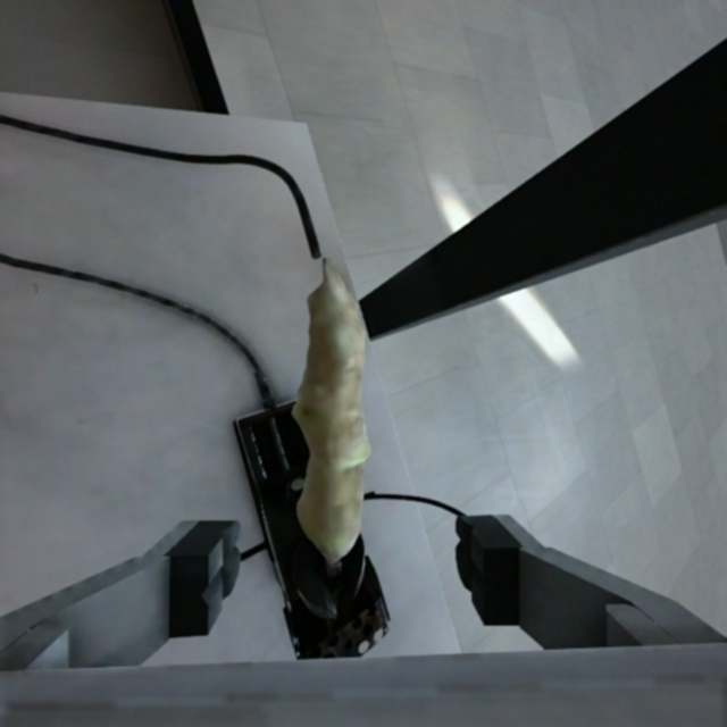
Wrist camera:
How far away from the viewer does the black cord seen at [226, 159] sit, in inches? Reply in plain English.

The depth of the black cord seen at [226, 159] is 7.9 in.

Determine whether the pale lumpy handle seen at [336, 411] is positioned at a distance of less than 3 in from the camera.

no

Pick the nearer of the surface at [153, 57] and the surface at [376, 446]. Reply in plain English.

Looking at the surface at [153, 57] and the surface at [376, 446], the camera sits closer to the surface at [376, 446].

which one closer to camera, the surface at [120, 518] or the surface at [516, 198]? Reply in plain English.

Of the surface at [120, 518] and the surface at [516, 198], the one in front from the camera's view is the surface at [516, 198].

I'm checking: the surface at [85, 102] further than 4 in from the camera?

yes

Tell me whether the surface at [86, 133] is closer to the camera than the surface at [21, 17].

yes

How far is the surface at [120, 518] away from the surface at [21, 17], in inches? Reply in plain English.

The estimated distance from the surface at [21, 17] to the surface at [120, 518] is 58.1 in.

